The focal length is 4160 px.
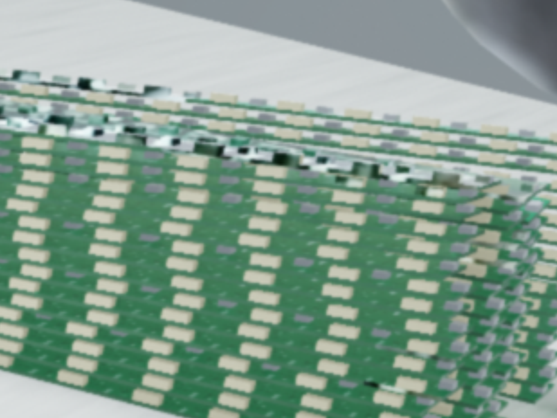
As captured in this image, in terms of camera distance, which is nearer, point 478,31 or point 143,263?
point 478,31

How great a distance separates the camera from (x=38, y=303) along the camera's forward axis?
3.786ft

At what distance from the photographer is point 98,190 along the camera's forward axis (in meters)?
1.145

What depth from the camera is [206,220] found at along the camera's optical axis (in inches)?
44.90

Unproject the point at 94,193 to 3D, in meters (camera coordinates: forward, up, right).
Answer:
(1.145, 0.004, -0.051)

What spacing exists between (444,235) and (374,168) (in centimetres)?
2.6

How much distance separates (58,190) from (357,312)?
0.323ft

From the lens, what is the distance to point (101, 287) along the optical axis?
1.148m

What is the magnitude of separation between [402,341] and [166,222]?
0.073 meters

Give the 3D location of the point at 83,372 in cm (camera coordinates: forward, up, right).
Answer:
(115.2, -4.5, -5.4)

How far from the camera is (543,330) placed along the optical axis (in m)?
1.251

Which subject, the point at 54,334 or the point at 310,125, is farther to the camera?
the point at 310,125

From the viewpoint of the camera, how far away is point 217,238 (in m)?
1.142

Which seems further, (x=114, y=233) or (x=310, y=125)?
(x=310, y=125)

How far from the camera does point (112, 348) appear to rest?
1.165 meters

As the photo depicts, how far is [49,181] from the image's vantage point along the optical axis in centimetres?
114.9

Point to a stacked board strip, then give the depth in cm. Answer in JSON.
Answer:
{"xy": [130, 157], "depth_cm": 114.9}

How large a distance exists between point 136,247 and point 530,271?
12.9 cm
